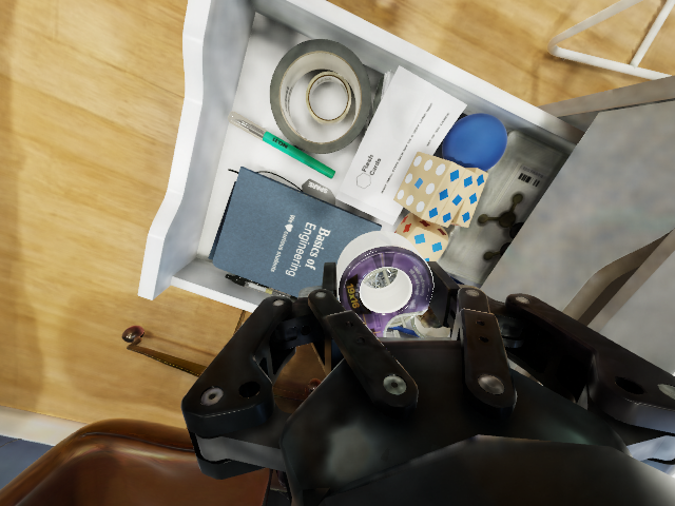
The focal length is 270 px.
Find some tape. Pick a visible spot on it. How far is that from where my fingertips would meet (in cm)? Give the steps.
Where the fingertips would meet: pixel (379, 273), depth ≈ 16.9 cm
Tape: pixel (378, 318), depth ≈ 15.1 cm
Ahead = object depth - fingertip depth = 15.1 - 16.9 = -1.8 cm
Right of the fingertips ≈ -0.3 cm
Down from the fingertips ≈ 2.5 cm
Total distance = √(ahead² + right² + down²) = √((-1.8)² + (-0.3)² + 2.5²) = 3.1 cm
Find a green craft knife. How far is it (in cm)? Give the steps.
Location: (280, 142)
Edge pixels: (263, 135), (334, 175)
Span in the image = √((334 - 263)² + (175 - 135)²) = 81 px
True span ≈ 9.2 cm
Depth = focal length · true span / span in the image = 270 · 9.2 / 81 = 30.7 cm
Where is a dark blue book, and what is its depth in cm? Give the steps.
Location: (308, 229)
Edge pixels: (271, 287), (306, 193)
Span in the image = √((306 - 271)² + (287 - 193)²) = 100 px
True span ≈ 12.9 cm
Depth = focal length · true span / span in the image = 270 · 12.9 / 100 = 34.8 cm
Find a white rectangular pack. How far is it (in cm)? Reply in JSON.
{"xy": [377, 166], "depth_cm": 29.3}
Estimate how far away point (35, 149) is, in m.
0.784
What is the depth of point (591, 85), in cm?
72.8
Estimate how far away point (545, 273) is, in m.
0.212
